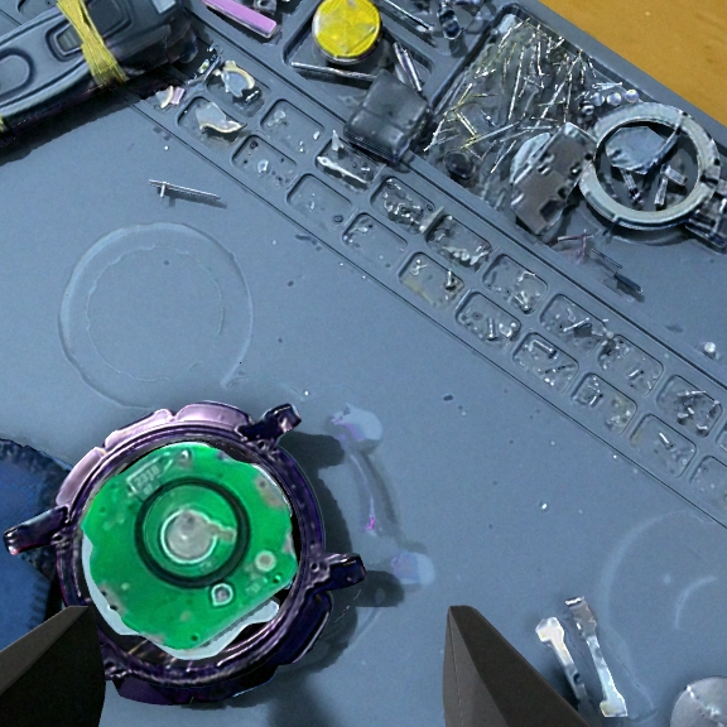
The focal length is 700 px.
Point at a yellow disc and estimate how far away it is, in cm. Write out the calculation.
Pixel: (346, 28)
Edge pixels: (311, 32), (382, 32)
Size in pixels = 382 − 311 = 71 px
Real size ≈ 1.5 cm
Distance = focal length × real size / size in pixels = 700 × 1.5 / 71 = 14.8 cm
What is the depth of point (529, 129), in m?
0.147
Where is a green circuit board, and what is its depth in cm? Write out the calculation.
Pixel: (183, 508)
Edge pixels: (104, 598), (269, 482)
Size in pixels = √((269 − 104)² + (598 − 482)²) = 202 px
Real size ≈ 3.6 cm
Distance = focal length × real size / size in pixels = 700 × 3.6 / 202 = 12.5 cm
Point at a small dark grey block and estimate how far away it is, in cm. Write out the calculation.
Pixel: (370, 129)
Edge pixels: (369, 149), (410, 87)
Size in pixels = √((410 − 369)² + (149 − 87)²) = 74 px
Real size ≈ 1.6 cm
Distance = focal length × real size / size in pixels = 700 × 1.6 / 74 = 15.1 cm
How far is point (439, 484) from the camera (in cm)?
14.5
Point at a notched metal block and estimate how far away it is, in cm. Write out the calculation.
Pixel: (566, 157)
Edge pixels: (517, 216), (594, 136)
Size in pixels = √((594 − 517)² + (216 − 136)²) = 111 px
Real size ≈ 2.4 cm
Distance = focal length × real size / size in pixels = 700 × 2.4 / 111 = 15.1 cm
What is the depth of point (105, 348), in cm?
14.7
